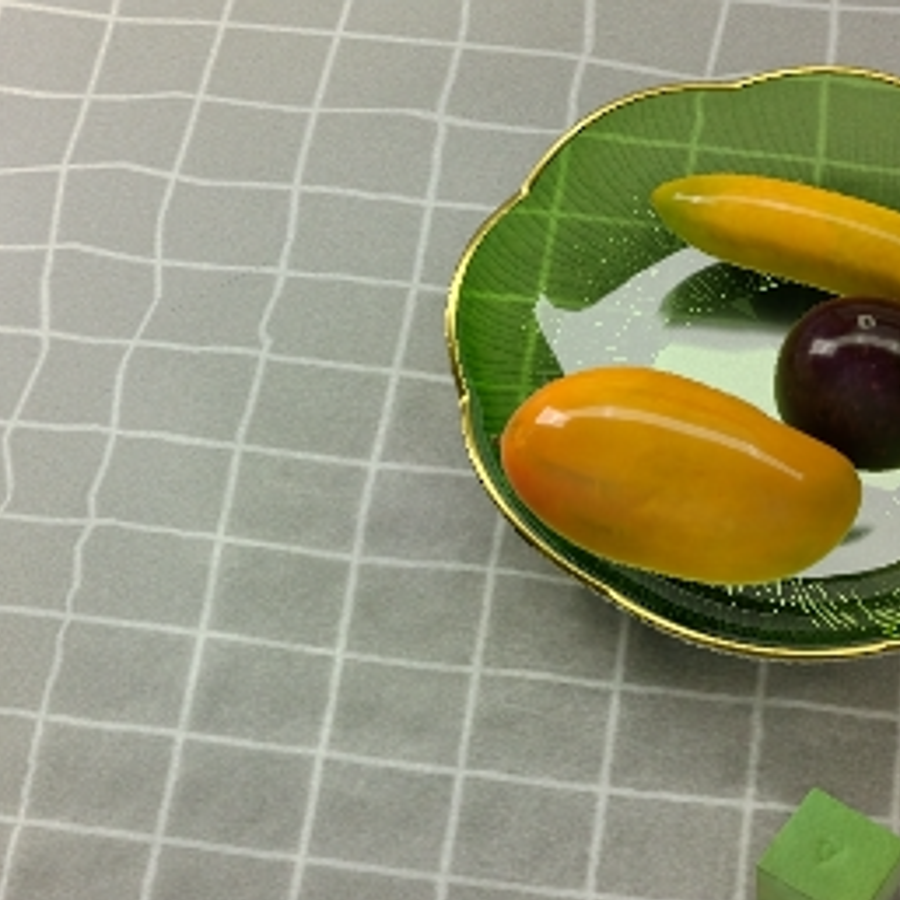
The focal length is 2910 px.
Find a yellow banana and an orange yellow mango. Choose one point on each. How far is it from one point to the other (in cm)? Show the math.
Yellow banana: at (716, 222), depth ≈ 103.8 cm
Orange yellow mango: at (572, 453), depth ≈ 95.5 cm
Difference across the image ≈ 10.1 cm
Depth difference = 103.8 − 95.5 = 8.3 cm
Straight-line distance = √(difference across the image² + depth difference²) = √(10.1² + 8.3²) = 13.1 cm
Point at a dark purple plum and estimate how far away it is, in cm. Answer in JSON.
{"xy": [870, 334], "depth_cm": 97.7}
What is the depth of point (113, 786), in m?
0.968
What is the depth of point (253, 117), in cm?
111.7
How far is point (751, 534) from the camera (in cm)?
95.1
